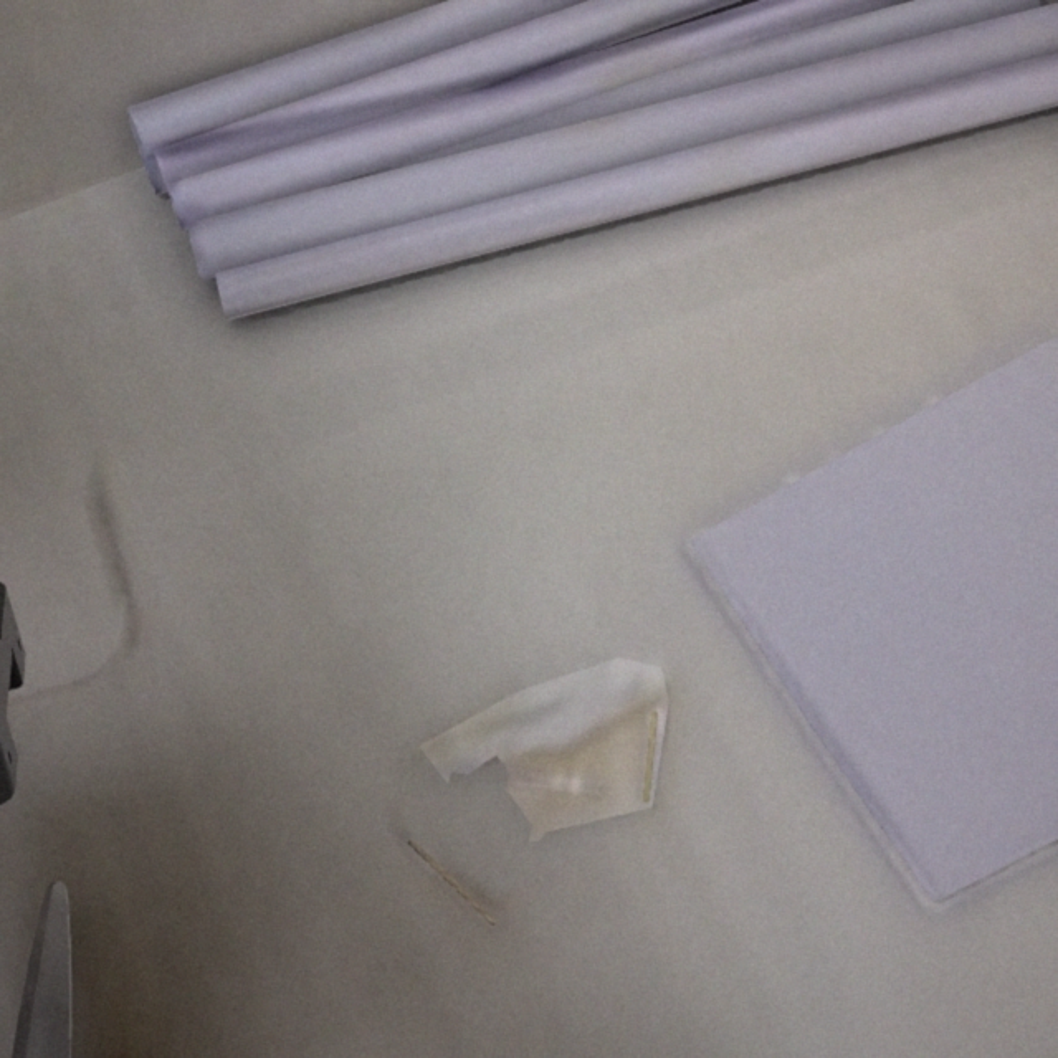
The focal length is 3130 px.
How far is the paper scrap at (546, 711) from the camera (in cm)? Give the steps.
Physical size ≈ 5.3 cm
Opposite edges: (429, 759), (657, 666)
Size in pixels = √((657 − 429)² + (759 − 666)²) = 246 px
Depth = focal length × physical size / size in pixels = 3130 × 5.3 / 246 = 67.4 cm
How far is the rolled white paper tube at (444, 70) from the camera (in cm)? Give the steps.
Physical size ≈ 1.0 cm
Opposite edges: (439, 53), (453, 95)
Size in pixels = √((453 − 439)² + (95 − 53)²) = 44 px
Depth = focal length × physical size / size in pixels = 3130 × 1.0 / 44 = 71.1 cm
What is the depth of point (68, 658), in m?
0.681
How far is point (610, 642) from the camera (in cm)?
67.5
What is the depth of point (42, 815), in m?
0.665
